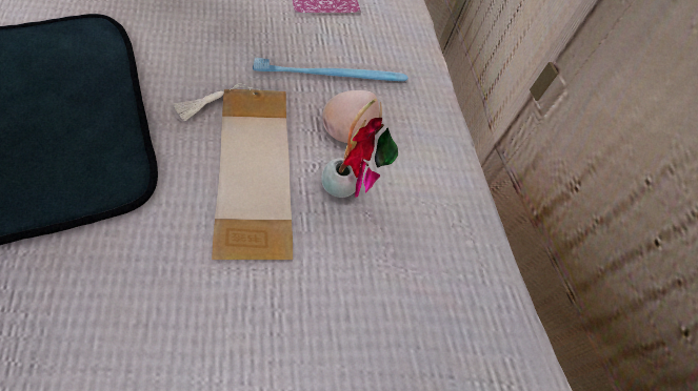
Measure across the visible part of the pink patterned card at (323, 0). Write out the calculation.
Physical size ≈ 9.4 cm
Endpoints: (291, 0), (356, 0)
Apparent size = 356 − 291 = 65 px
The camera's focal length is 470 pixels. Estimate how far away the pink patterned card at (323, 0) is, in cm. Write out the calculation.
Depth = focal length × physical size / apparent size = 470 × 9.4 / 65 = 68.0 cm
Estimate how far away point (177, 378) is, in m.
0.37
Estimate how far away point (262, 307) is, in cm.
41.3
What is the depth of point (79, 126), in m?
0.49
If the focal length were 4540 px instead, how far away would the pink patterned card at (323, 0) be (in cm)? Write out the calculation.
Depth = focal length × physical size / apparent size = 4540 × 9.4 / 65 = 656.6 cm
